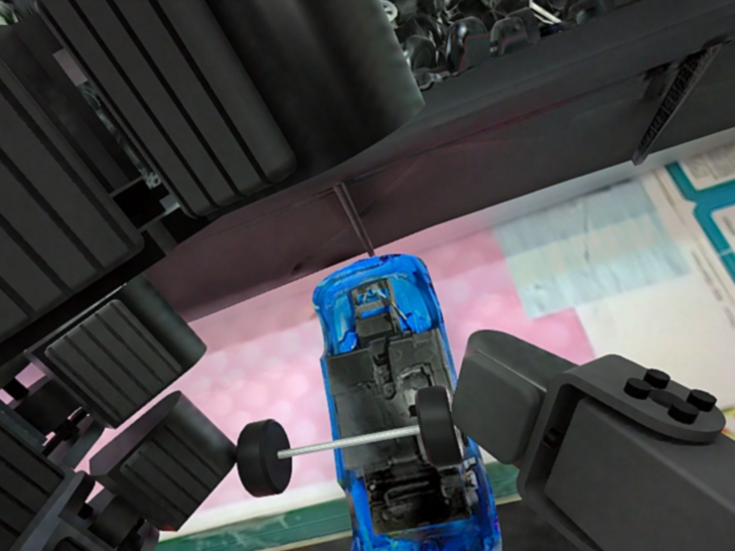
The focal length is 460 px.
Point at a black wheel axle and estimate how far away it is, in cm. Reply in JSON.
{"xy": [265, 467], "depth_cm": 11.6}
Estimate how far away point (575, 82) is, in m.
0.144
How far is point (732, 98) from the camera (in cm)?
18.8
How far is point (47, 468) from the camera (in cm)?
8.5
